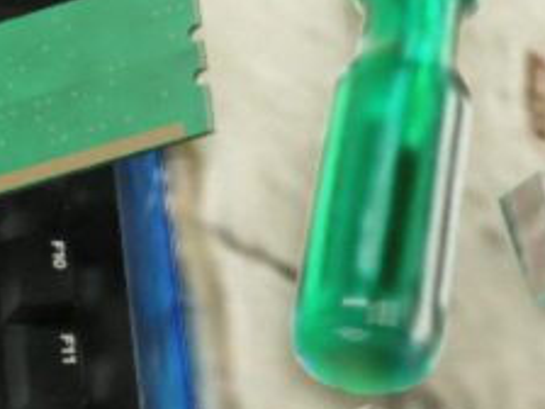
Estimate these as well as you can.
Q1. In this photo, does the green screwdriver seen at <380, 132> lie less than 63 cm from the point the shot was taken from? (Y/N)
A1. Y.

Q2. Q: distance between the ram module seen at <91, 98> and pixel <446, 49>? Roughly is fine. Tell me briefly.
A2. Just about 6 cm.

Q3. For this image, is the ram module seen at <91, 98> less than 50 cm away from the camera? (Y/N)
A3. Y.

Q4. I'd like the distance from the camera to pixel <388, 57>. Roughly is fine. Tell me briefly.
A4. That's 27 cm.

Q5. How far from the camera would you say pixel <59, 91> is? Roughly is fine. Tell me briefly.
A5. 28 cm, roughly.

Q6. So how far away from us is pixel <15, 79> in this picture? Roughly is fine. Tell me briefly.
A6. That's 28 cm.

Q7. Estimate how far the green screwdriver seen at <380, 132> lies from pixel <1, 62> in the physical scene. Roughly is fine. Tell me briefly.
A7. Roughly 6 cm in a straight line.

